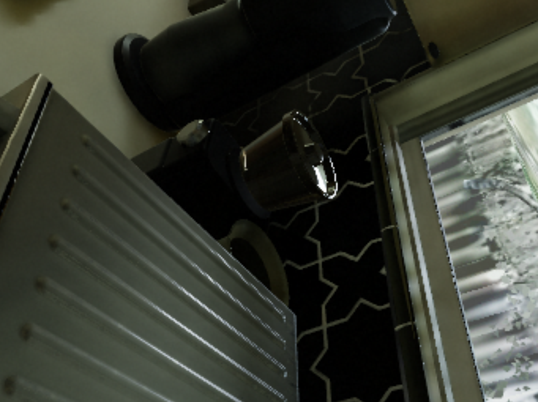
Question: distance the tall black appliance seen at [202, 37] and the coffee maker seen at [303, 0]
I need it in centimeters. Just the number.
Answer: 17.1

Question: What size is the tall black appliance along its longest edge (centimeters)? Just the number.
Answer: 18.7

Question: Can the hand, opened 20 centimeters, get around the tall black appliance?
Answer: Yes

